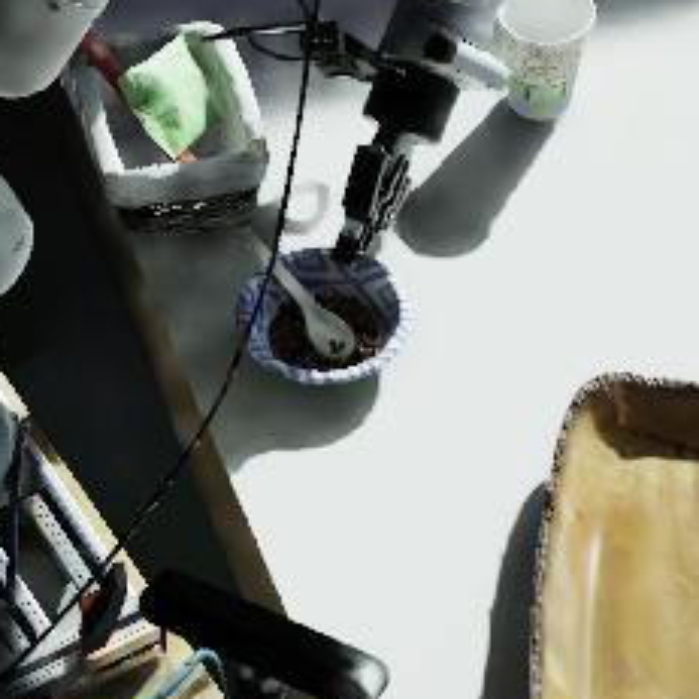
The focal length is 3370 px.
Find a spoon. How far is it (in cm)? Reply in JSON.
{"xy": [322, 325], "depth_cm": 291.1}
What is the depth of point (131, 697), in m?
2.675
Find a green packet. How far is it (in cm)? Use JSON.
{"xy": [161, 95], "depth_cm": 298.8}
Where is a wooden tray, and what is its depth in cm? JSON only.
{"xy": [691, 664], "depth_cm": 266.7}
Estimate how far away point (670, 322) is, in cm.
292.1
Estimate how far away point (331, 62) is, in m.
2.922
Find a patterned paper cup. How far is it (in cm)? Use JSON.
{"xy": [540, 19], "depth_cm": 307.5}
